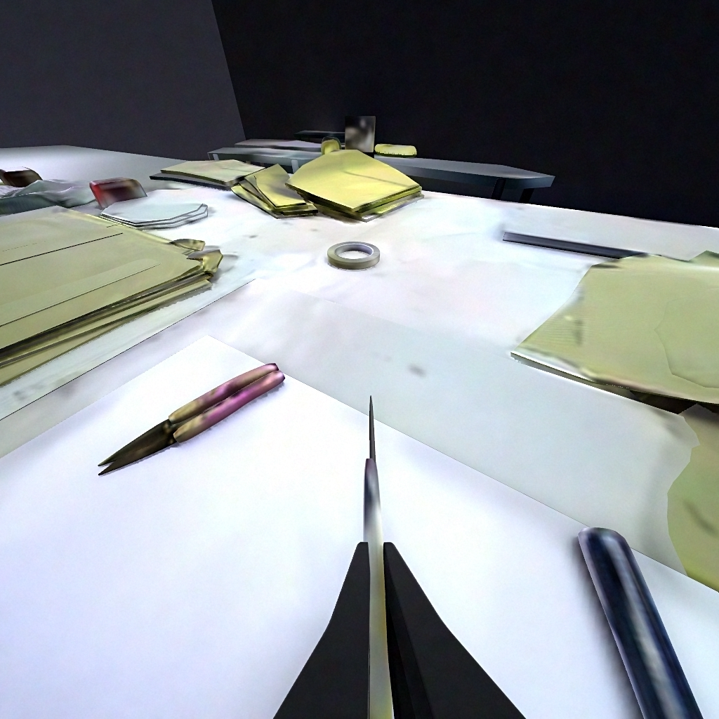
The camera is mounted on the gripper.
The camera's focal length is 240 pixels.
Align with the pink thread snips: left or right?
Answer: Left.
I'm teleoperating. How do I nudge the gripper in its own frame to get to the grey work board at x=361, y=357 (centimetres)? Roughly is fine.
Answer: Left by 0 cm, up by 6 cm and forward by 12 cm.
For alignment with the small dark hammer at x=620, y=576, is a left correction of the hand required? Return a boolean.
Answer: False
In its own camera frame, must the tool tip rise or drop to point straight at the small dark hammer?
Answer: Down.
